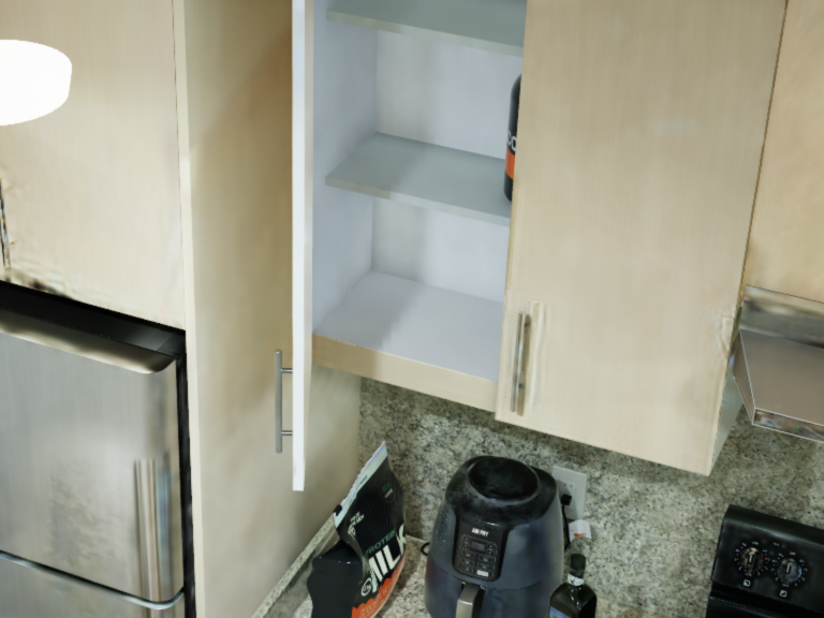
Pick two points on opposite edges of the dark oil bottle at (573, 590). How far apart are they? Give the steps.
Physical span ≈ 7.7 cm
Opposite edges: (553, 590), (593, 590)
Span in pixels = 593 − 553 = 40 px
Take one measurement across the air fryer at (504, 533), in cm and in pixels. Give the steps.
Physical span ≈ 26.4 cm
Opposite edges: (482, 585), (533, 466)
Span in pixels = √((533 − 482)² + (585 − 466)²) = 129 px
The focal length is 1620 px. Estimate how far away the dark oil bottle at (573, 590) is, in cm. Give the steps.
Distance = focal length × physical span ÷ span in pixels = 1620 × 7.7 ÷ 40 = 311.9 cm
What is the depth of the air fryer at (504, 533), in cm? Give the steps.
Distance = focal length × physical span ÷ span in pixels = 1620 × 26.4 ÷ 129 = 331.5 cm
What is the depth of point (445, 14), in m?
2.82
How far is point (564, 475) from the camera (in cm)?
336.5
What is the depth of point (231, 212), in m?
2.71
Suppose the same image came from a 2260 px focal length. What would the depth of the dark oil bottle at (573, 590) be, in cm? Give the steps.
Distance = focal length × physical span ÷ span in pixels = 2260 × 7.7 ÷ 40 = 435.1 cm
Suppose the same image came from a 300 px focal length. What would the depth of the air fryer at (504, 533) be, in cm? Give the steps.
Distance = focal length × physical span ÷ span in pixels = 300 × 26.4 ÷ 129 = 61.4 cm
